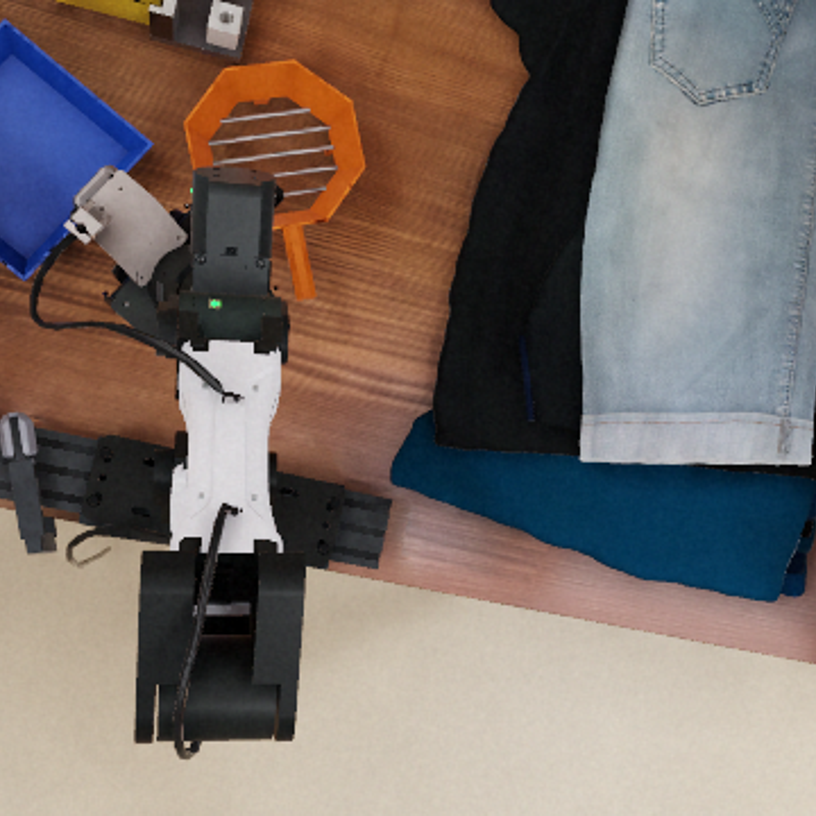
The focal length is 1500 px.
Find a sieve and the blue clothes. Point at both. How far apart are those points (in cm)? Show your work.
Sieve: at (261, 85), depth: about 125.4 cm
Blue clothes: at (678, 524), depth: about 131.7 cm
Gap across the image: about 51.2 cm
Depth gap = 131.7 - 125.4 = 6.3 cm
Straight-line distance = sqrt(gap across the image^2 + depth gap^2) = sqrt(51.2^2 + 6.3^2) = 51.6 cm
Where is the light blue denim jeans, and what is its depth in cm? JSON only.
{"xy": [740, 291], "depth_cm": 129.5}
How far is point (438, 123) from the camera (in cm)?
132.7
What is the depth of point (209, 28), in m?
1.226
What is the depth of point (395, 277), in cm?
130.3
